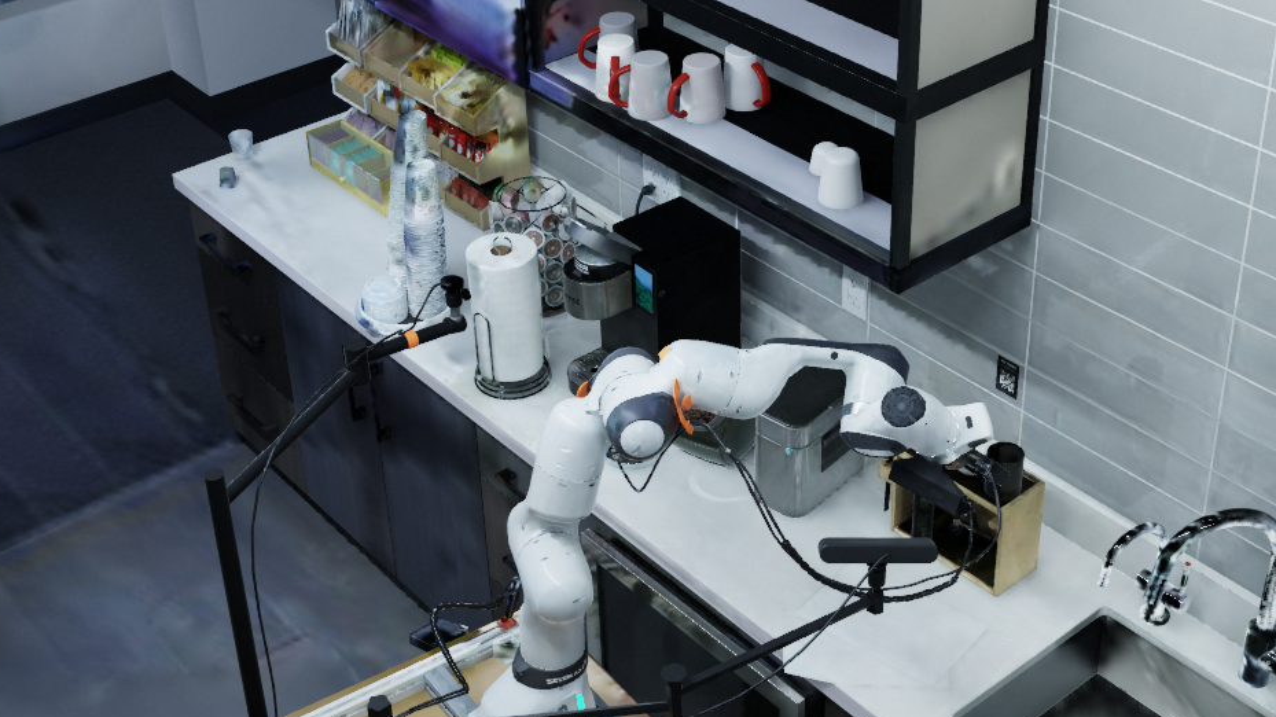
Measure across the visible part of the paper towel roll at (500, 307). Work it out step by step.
Actual size ≈ 14.3 cm
Opposite edges: (471, 311), (541, 303)
Size in pixels = sqrt((541 - 471)^2 + (311 - 303)^2) = 70 px
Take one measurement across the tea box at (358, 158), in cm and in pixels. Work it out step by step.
Actual size ≈ 14.2 cm
Opposite edges: (340, 185), (372, 138)
Size in pixels = sqrt((372 - 340)^2 + (185 - 138)^2) = 57 px
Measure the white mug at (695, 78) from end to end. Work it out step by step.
Actual size ≈ 13.2 cm
Opposite edges: (695, 53), (695, 123)
Size in pixels = 123 - 53 = 70 px
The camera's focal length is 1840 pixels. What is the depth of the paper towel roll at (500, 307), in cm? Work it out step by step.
Depth = focal length * actual size / size in pixels = 1840 * 14.3 / 70 = 375.9 cm
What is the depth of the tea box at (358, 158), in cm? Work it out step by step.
Depth = focal length * actual size / size in pixels = 1840 * 14.2 / 57 = 458.4 cm
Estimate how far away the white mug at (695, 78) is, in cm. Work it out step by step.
Depth = focal length * actual size / size in pixels = 1840 * 13.2 / 70 = 347.0 cm
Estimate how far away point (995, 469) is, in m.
3.053
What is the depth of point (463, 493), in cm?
406.2
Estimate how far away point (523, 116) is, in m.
4.405
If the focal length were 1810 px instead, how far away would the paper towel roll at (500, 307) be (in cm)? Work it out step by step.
Depth = focal length * actual size / size in pixels = 1810 * 14.3 / 70 = 369.8 cm
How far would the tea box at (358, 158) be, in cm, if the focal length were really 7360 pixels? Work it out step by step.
Depth = focal length * actual size / size in pixels = 7360 * 14.2 / 57 = 1833.5 cm
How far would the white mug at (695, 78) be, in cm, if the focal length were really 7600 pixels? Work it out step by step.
Depth = focal length * actual size / size in pixels = 7600 * 13.2 / 70 = 1433.1 cm
